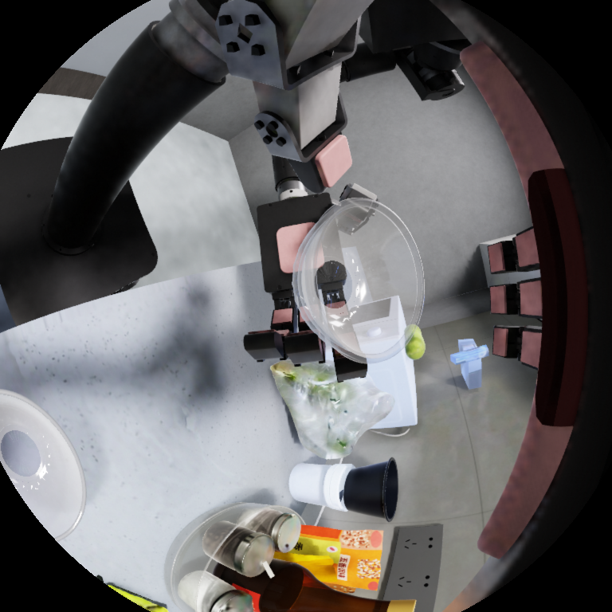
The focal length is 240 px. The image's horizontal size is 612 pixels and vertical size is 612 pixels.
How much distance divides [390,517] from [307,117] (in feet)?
1.926

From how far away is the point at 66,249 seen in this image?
38.2 cm

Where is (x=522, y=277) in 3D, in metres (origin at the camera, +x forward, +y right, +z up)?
(0.863, 1.130, 0.148)

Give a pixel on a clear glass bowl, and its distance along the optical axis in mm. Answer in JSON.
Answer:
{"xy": [373, 260], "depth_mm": 233}

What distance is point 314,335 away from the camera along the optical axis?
0.573 feet

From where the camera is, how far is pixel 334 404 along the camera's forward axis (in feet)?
1.370

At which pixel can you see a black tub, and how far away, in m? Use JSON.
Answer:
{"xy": [380, 478], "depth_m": 0.344}

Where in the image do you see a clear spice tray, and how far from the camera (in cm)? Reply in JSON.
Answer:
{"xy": [198, 532], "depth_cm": 17.9}

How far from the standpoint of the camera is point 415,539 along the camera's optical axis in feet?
0.847

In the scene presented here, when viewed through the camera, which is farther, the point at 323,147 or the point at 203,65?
the point at 203,65

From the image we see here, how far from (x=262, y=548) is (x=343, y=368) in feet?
0.877

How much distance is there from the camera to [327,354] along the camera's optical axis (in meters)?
0.608

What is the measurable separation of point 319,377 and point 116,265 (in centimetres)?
65.1

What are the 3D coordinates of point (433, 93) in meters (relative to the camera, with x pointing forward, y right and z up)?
(0.378, 0.336, 0.562)

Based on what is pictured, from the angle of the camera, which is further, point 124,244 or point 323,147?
point 124,244

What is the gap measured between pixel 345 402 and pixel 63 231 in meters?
0.747

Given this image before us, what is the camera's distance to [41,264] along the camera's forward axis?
0.317 metres

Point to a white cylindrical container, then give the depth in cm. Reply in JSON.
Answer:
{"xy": [310, 490], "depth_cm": 38.6}

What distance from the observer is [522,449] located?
0.009 m

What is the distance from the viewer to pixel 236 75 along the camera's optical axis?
47 millimetres

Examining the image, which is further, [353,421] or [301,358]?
[353,421]
